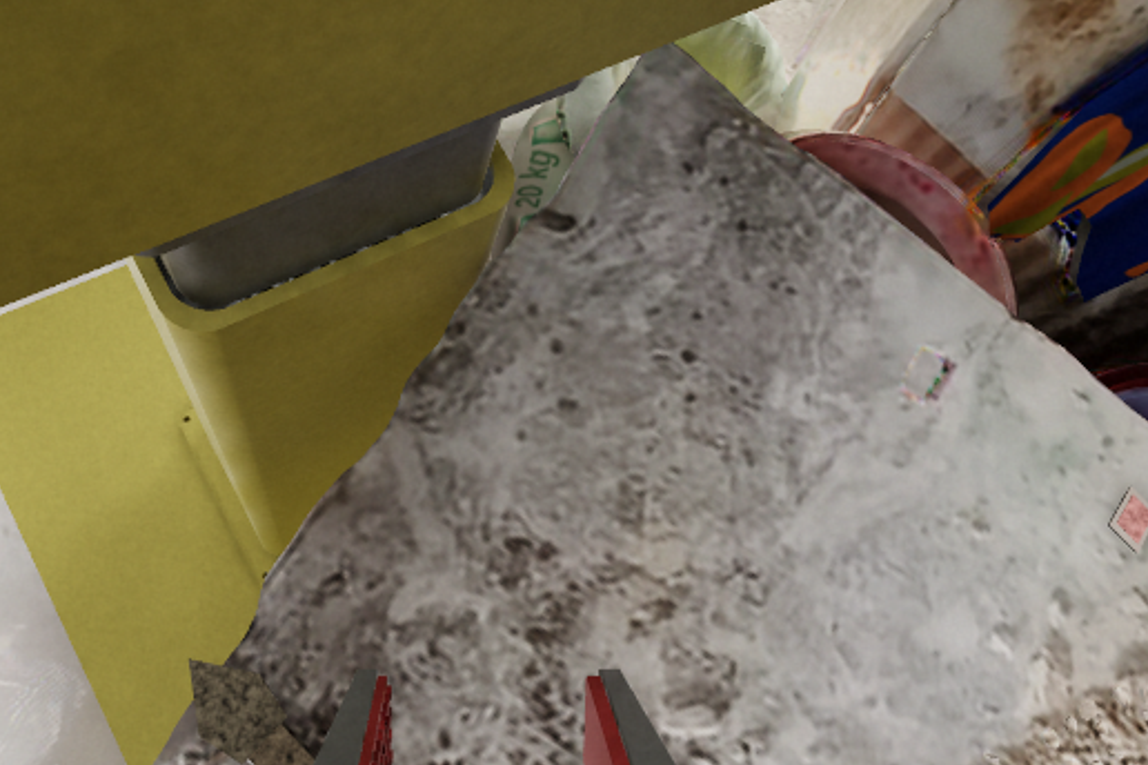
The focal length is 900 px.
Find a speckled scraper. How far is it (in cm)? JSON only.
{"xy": [228, 726], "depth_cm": 31.9}
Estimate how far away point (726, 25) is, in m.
1.031
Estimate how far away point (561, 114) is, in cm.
105.2
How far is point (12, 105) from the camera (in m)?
0.163
